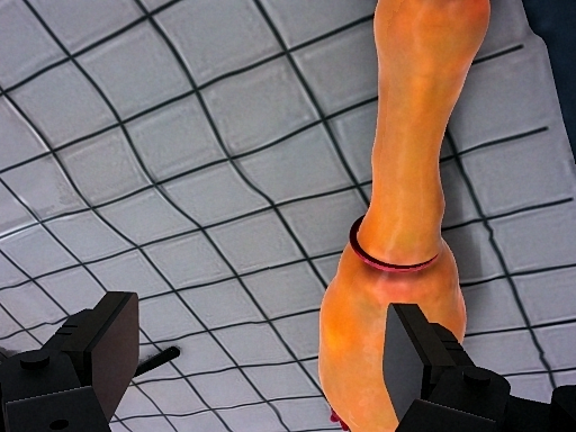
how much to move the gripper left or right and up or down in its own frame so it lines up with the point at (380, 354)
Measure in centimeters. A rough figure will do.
Right: 5 cm / down: 6 cm.
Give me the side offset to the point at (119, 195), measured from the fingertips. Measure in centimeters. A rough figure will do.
Left: 8 cm.
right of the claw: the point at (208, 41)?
No.
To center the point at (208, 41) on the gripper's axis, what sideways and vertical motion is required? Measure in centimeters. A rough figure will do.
Left: 3 cm / up: 8 cm.
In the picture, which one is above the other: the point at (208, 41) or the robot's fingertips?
The point at (208, 41).
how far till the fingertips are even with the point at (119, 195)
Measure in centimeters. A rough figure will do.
16 cm.
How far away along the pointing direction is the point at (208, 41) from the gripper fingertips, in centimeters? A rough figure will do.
12 cm.
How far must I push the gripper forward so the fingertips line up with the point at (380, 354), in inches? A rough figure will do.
4 in.
